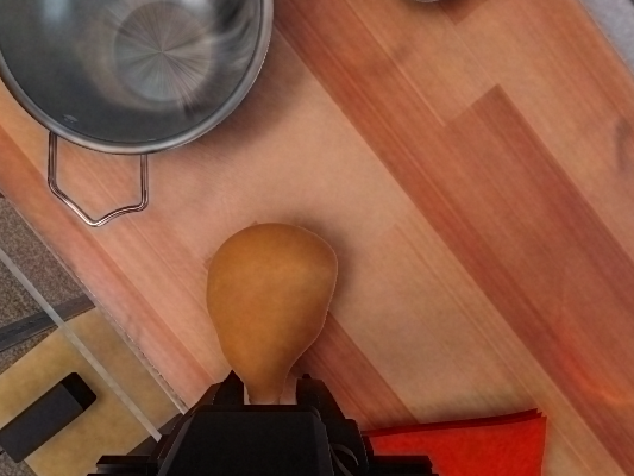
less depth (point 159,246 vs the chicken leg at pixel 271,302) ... the chicken leg at pixel 271,302
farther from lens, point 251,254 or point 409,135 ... point 409,135
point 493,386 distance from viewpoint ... 6.0 inches
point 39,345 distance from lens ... 18.5 inches
